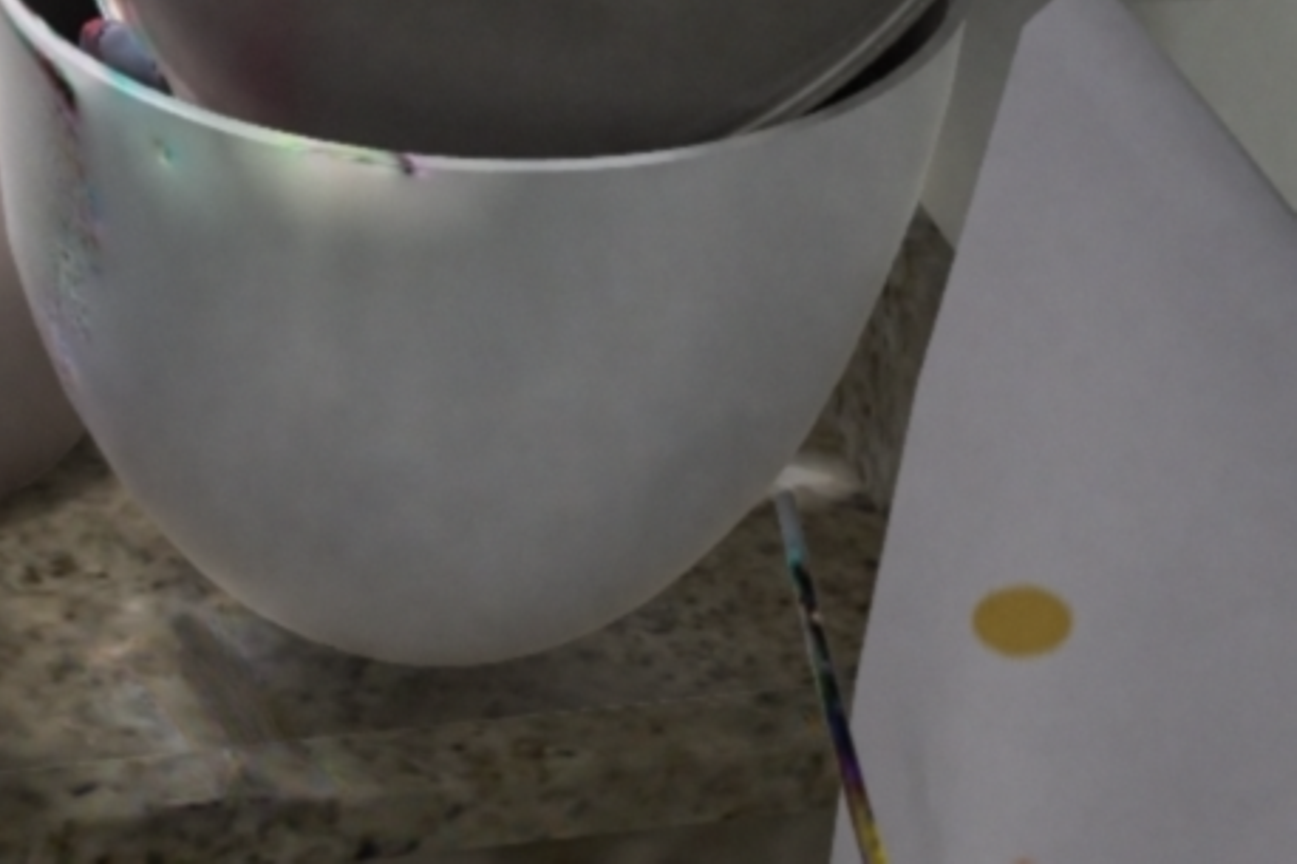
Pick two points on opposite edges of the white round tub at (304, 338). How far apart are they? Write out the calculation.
Actual span ≈ 19.5 cm
Edges: (3, 199), (860, 334)
Span in the image = √((860 − 3)² + (334 − 199)²) = 868 px
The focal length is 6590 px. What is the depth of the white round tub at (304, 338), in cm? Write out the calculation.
Distance = focal length × actual span ÷ span in the image = 6590 × 19.5 ÷ 868 = 148.0 cm
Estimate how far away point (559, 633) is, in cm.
151.9
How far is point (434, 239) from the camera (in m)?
1.413
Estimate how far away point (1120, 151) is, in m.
1.272
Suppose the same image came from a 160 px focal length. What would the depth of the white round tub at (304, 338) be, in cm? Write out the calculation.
Distance = focal length × actual span ÷ span in the image = 160 × 19.5 ÷ 868 = 3.6 cm
